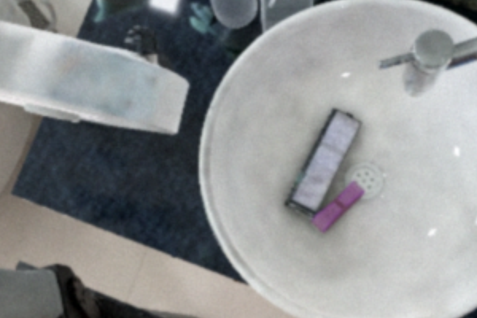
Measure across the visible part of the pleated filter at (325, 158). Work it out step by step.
Physical size ≈ 15.2 cm
Endpoints: (298, 212), (348, 113)
Size in pixels = √((348 - 298)² + (212 - 113)²) = 111 px
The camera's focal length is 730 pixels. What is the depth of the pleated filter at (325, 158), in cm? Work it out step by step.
Depth = focal length × physical size / size in pixels = 730 × 15.2 / 111 = 100.0 cm
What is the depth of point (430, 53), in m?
0.634
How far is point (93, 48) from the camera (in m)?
0.750
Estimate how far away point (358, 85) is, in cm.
99.9
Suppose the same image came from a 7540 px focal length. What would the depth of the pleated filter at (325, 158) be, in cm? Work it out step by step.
Depth = focal length × physical size / size in pixels = 7540 × 15.2 / 111 = 1032.5 cm
